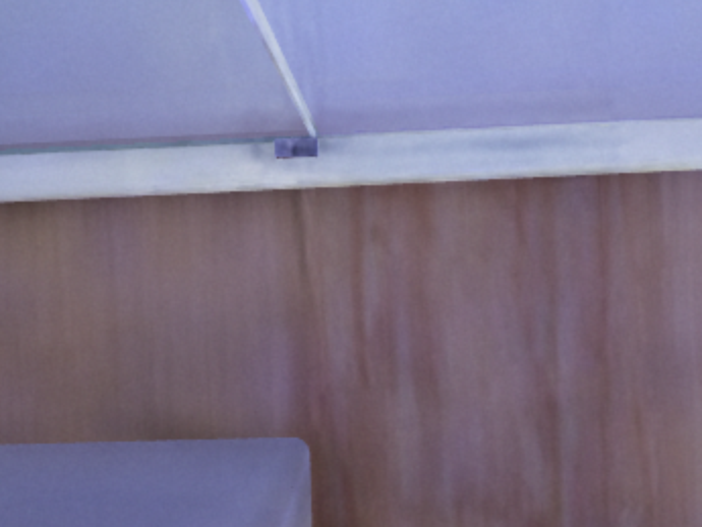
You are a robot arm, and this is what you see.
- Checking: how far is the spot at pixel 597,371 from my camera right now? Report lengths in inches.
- The range from the camera to the spot at pixel 597,371 is 53.3in.
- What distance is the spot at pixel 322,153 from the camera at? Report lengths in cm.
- In this image, the depth of the spot at pixel 322,153 is roughly 133.9cm.
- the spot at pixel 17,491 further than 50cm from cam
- Yes.
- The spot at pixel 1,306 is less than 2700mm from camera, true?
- Yes.
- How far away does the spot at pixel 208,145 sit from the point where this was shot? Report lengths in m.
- The estimated depth of the spot at pixel 208,145 from the camera is 1.335m.
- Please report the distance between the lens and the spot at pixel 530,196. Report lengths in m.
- The depth of the spot at pixel 530,196 is 1.363m.
